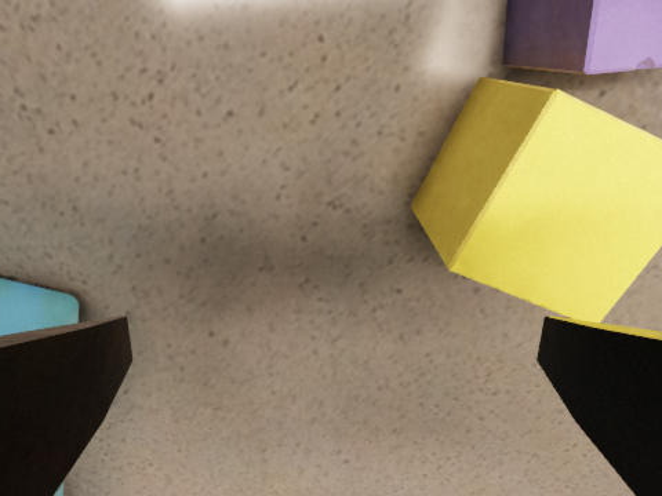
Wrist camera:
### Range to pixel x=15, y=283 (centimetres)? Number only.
19.5

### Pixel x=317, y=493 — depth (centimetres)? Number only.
26.3

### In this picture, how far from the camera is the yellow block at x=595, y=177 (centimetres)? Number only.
12.8

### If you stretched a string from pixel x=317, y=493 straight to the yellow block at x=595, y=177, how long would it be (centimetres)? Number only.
22.7

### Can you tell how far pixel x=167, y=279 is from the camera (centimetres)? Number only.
20.3

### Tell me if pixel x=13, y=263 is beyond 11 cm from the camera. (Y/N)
Y

